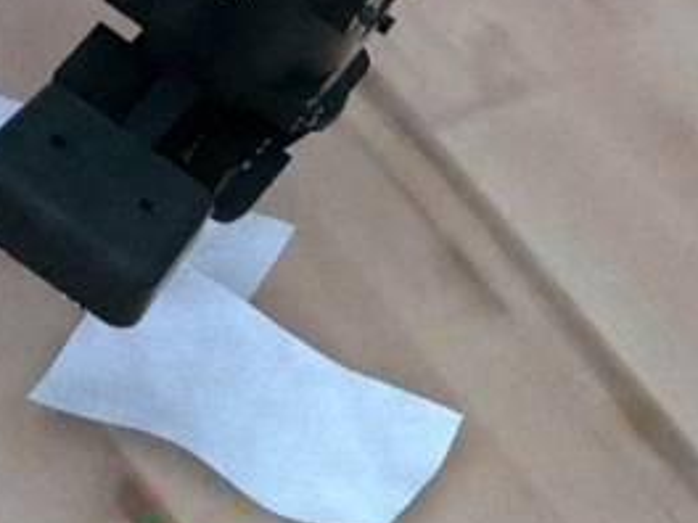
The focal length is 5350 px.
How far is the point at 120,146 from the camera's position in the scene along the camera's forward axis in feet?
4.229

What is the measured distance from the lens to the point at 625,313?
55.61 inches

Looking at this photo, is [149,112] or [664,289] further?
[664,289]

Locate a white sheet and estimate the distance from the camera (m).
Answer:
[236,402], 1.373 m

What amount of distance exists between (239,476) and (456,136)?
146 mm

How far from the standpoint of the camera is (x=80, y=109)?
1.291 metres

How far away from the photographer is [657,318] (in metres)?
1.412

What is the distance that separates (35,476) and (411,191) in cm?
14.5

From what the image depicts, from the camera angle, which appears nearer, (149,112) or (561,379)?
(149,112)

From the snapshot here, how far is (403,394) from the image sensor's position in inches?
54.25

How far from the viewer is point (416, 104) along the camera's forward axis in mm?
1460

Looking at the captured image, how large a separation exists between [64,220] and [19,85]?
0.187m

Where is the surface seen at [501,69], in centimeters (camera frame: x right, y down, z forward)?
(4.2, -5.3, 147.2)

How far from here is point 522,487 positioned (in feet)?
4.486

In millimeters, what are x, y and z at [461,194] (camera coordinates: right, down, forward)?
(30, -18, 1438)

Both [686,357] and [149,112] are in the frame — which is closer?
[149,112]

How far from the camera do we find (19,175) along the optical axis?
127.4 cm

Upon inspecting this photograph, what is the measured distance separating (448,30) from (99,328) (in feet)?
0.516
